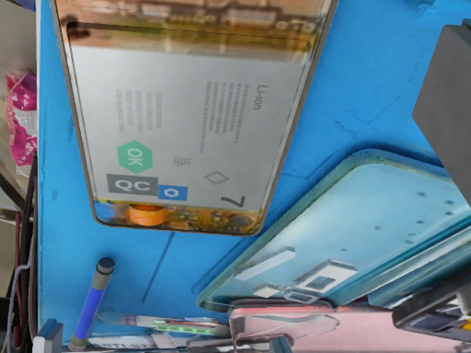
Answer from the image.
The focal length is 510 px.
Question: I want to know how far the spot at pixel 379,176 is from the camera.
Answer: about 18.8 centimetres

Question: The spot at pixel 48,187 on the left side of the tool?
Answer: yes

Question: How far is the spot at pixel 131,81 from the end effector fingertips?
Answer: about 6.2 centimetres

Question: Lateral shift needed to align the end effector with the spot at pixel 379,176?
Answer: right by 6.9 centimetres

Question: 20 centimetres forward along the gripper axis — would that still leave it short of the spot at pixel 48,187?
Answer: no

